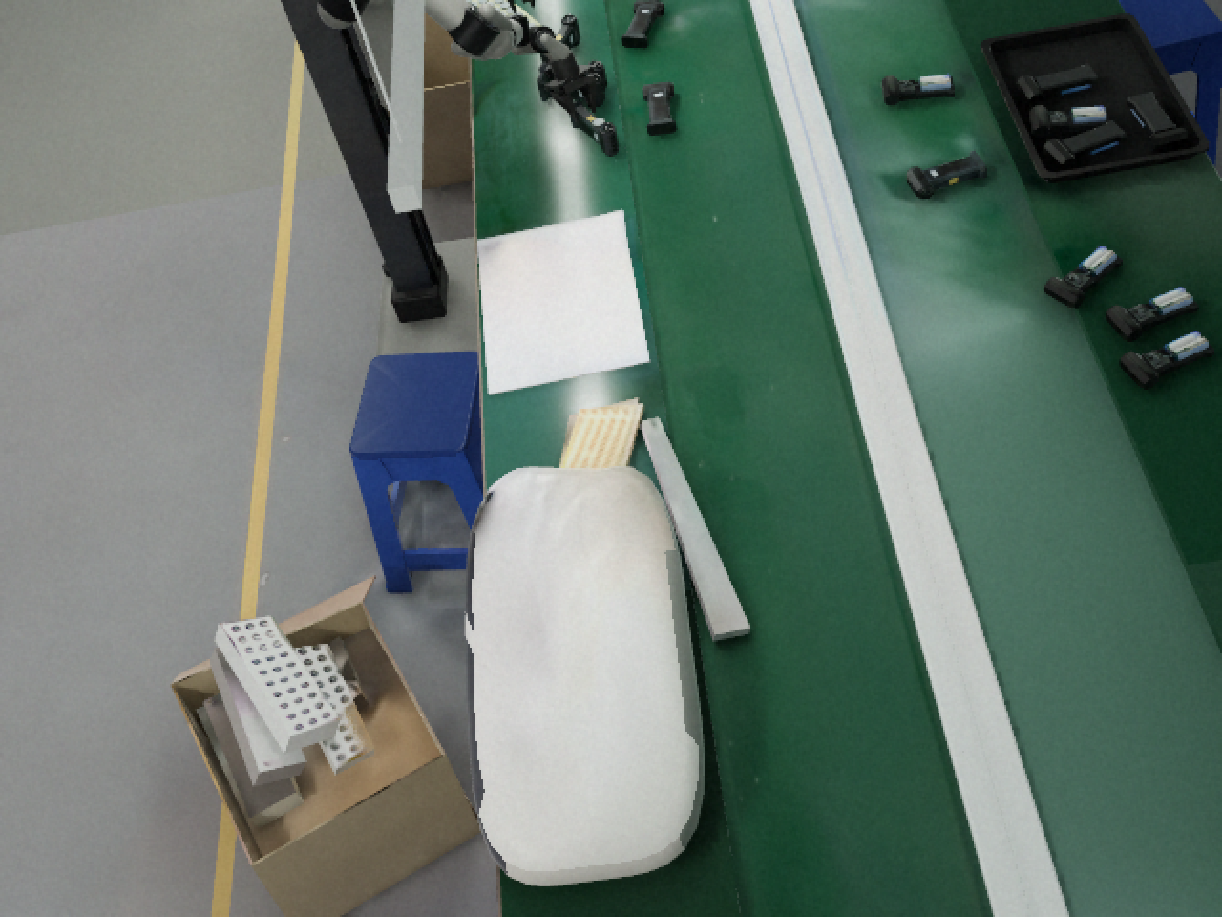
Would the white sheet at x=581, y=268 go between two walls 0.77 meters apart? Write 1 for yes and 0 for no.

1

How broad is the white perforated block at x=247, y=644?

~0.12 meters

Say how far the grey bar at x=715, y=583 is from the white perforated block at x=247, y=644.

~1.00 meters

